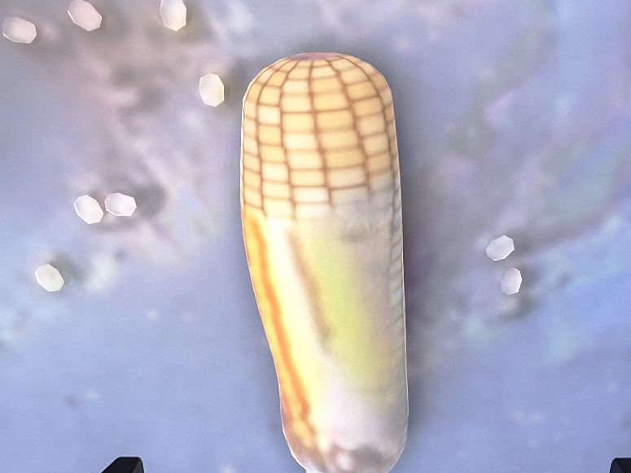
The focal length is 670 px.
nearer the camera, the surface at <324, 82> or the ear near <332, 364>: the surface at <324, 82>
range to the surface at <265, 145>: 17.0 cm
the surface at <266, 238> depth (from camera): 17.9 cm
the surface at <396, 162> camera range: 17.7 cm
the surface at <382, 351> observed depth: 18.8 cm
depth at the surface at <340, 62>: 16.7 cm
